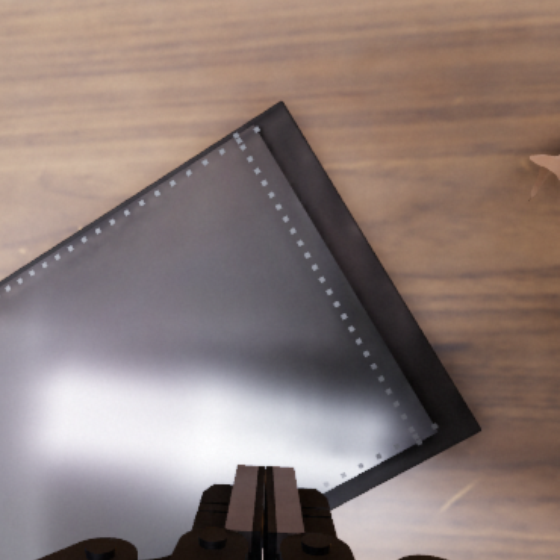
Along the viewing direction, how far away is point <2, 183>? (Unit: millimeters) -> 220
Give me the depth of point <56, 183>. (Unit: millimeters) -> 218
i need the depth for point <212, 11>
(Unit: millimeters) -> 216
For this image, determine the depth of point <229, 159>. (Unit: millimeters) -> 208
